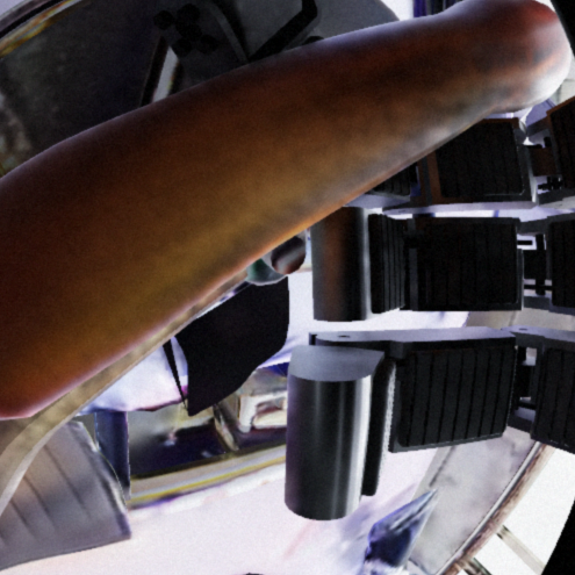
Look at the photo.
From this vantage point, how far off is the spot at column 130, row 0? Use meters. It's roughly 0.078 meters from the lens.
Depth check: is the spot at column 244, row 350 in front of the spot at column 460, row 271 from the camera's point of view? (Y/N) N.
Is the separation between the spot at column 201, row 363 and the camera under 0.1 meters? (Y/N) N.
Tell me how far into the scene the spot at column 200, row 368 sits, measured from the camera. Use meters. Depth: 0.278 meters.
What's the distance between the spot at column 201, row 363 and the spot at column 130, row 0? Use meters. ~0.248 meters
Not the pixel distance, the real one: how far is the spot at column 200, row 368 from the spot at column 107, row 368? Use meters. Looks like 0.208 meters.
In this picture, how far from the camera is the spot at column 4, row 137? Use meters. Depth: 0.075 meters.
